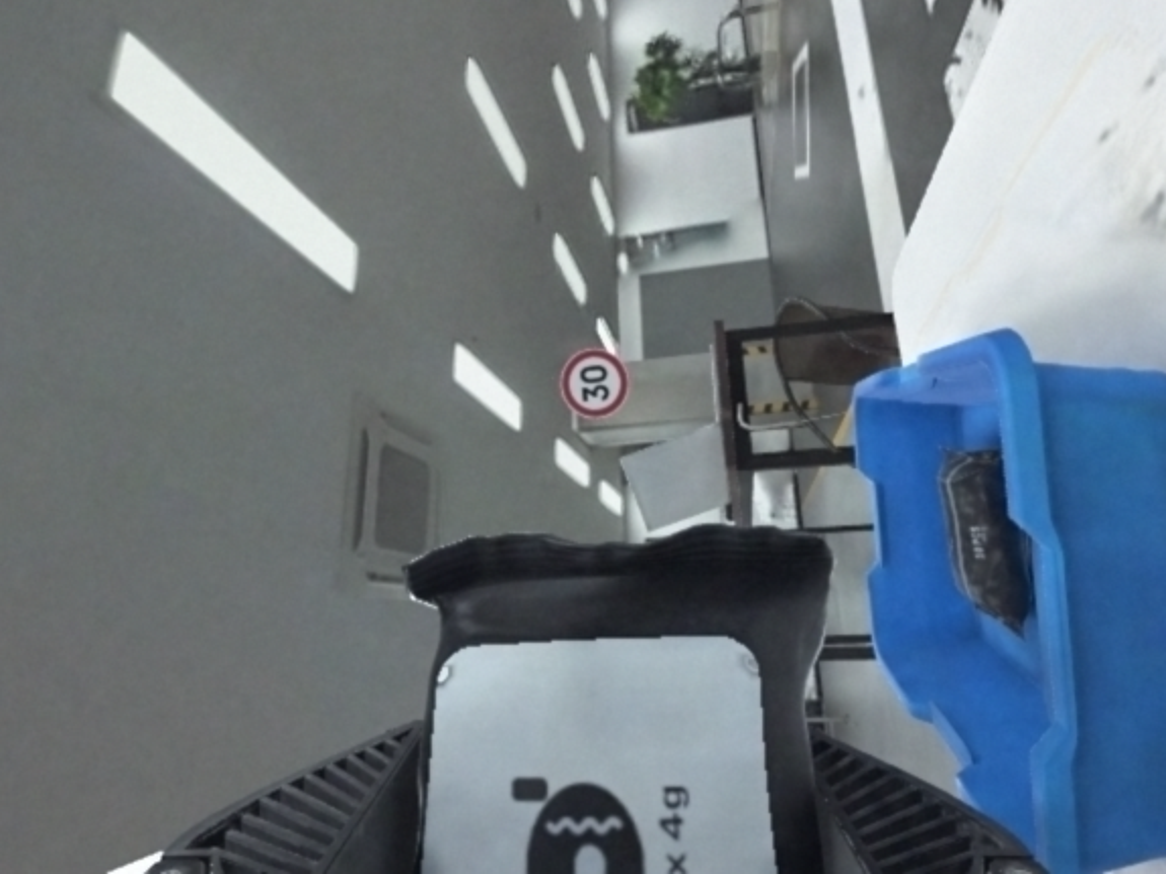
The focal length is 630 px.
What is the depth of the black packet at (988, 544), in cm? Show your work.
Real span: about 11.8 cm
Edges: (973, 450), (1001, 622)
Span in the image = sqrt((1001 - 973)^2 + (622 - 450)^2) = 174 px
Depth = focal length * real span / span in the image = 630 * 11.8 / 174 = 42.7 cm
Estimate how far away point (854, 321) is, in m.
1.40
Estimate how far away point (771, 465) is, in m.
1.35
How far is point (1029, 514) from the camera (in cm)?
23.6
